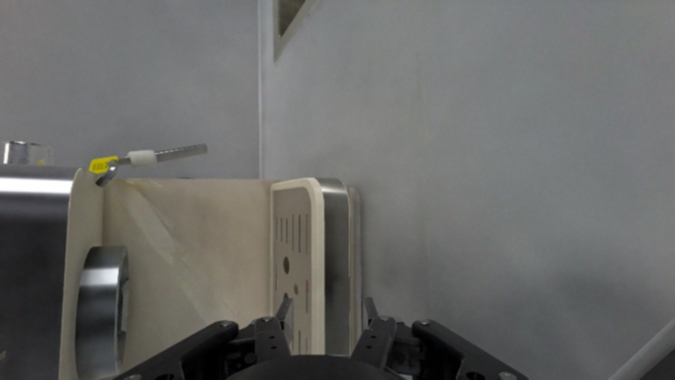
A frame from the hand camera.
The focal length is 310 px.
Q1. is the point at [163, 148] left of the jaws
Reply YES or NO.
A1. YES

Q2. In the eye-in-hand camera, how far vertically is the point at [163, 148] from the gripper's approach line?
A2. up by 145 millimetres

Q3. Measure the sideways offset of the point at [269, 295] from the jaws.
A3. left by 63 millimetres

Q4. Is the point at [381, 164] right of the gripper or left of it?
A4. right

Q5. Would a 10 millimetres advance of the TCP along its approach vector fall short of the drip tray seen at [330, 306]? Reply YES or NO.
A5. YES

Q6. Approach-axis distance from fingertips to the point at [269, 295], please.
A6. 116 millimetres

Q7. Estimate the camera's range to the point at [163, 148].
A7. 434 millimetres

Q8. Is the gripper going to be short of the point at [381, 164] even after moving 20 millimetres in the direction it points? Reply YES or NO.
A8. YES

